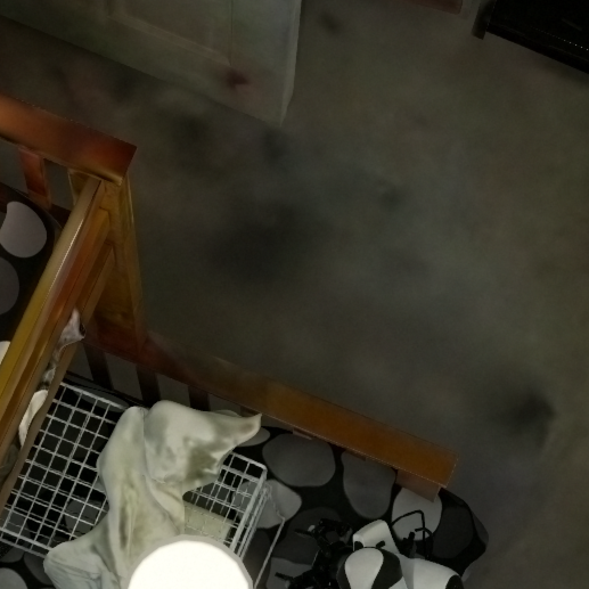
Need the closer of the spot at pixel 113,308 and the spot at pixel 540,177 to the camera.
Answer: The spot at pixel 113,308
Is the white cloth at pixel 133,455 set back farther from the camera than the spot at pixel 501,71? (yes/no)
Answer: No
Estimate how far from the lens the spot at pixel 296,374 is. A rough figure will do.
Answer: Approximately 5.5 m
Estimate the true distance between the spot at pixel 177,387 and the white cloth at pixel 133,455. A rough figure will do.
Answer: Approximately 1.3 m
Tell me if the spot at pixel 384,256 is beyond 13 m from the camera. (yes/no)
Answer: No
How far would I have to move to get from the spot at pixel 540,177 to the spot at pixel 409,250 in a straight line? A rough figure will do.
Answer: Approximately 0.3 m
